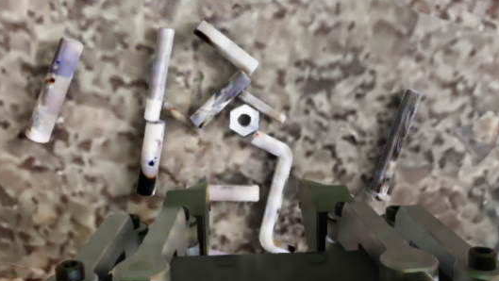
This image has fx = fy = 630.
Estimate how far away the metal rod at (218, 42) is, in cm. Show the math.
Real span ≈ 3.0 cm
Edge pixels: (197, 26), (254, 69)
Span in the image = √((254 − 197)² + (69 − 26)²) = 71 px
Depth = focal length × real span / span in the image = 630 × 3.0 / 71 = 26.6 cm
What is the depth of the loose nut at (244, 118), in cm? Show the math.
Real span ≈ 1.4 cm
Edge pixels: (244, 103), (244, 136)
Span in the image = 136 − 103 = 33 px
Depth = focal length × real span / span in the image = 630 × 1.4 / 33 = 26.7 cm
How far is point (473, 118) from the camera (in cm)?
27.6
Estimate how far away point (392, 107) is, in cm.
27.4
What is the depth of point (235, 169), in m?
0.277
